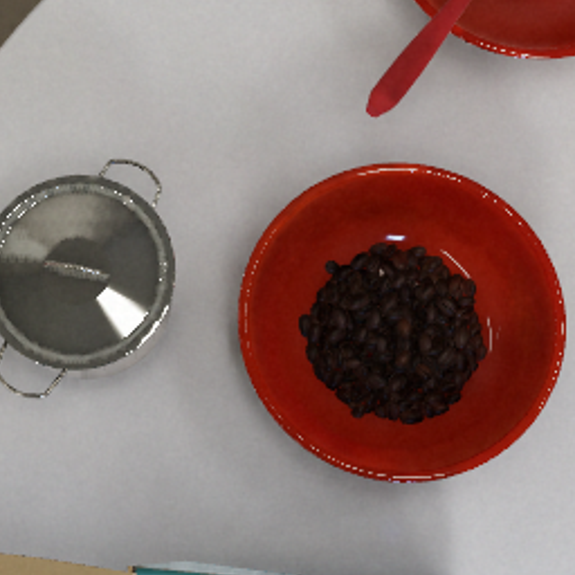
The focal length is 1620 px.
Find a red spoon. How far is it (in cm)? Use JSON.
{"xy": [400, 81], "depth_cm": 80.5}
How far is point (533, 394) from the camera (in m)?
0.803
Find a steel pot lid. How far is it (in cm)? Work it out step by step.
Position in the image: (46, 297)
Endpoints: (77, 175), (77, 370)
Apparent size = 370 − 175 = 195 px
Real size ≈ 10.0 cm
Depth = focal length × real size ÷ apparent size = 1620 × 10.0 ÷ 195 = 83.1 cm
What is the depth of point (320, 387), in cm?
85.2
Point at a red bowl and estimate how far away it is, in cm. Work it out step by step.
Position in the image: (522, 295)
Endpoints: (238, 322), (565, 322)
Apparent size = 565 − 238 = 327 px
Real size ≈ 16.2 cm
Depth = focal length × real size ÷ apparent size = 1620 × 16.2 ÷ 327 = 80.3 cm
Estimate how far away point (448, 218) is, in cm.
85.2
